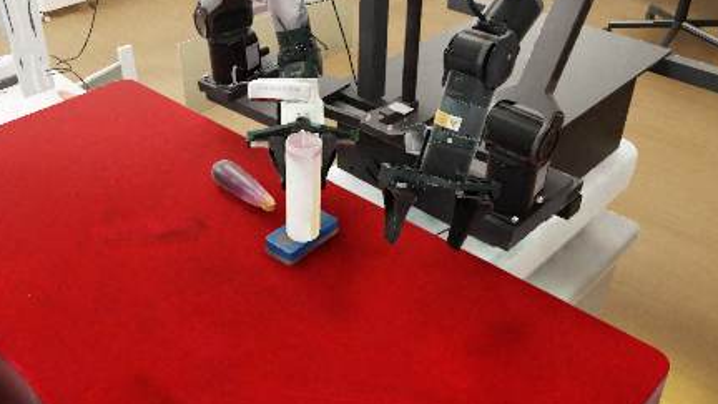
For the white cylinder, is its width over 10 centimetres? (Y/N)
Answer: N
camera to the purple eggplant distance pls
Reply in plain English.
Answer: Measured from the camera, the purple eggplant is 123.9 centimetres away.
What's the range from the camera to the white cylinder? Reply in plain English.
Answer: The camera is separated from the white cylinder by 103.7 centimetres.
